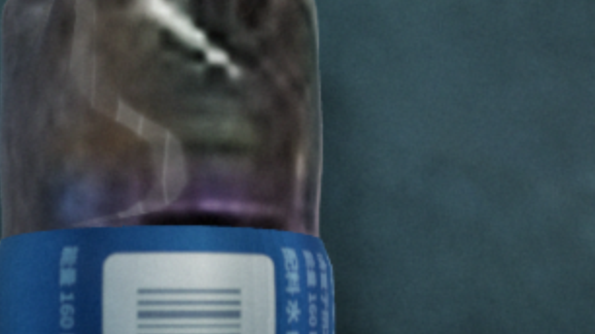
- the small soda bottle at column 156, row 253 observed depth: 10.3 centimetres
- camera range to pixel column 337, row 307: 16.5 centimetres
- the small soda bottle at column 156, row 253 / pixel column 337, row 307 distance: 7.0 centimetres
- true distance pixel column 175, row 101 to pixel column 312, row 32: 3.2 centimetres
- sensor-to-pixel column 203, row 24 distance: 11.3 centimetres
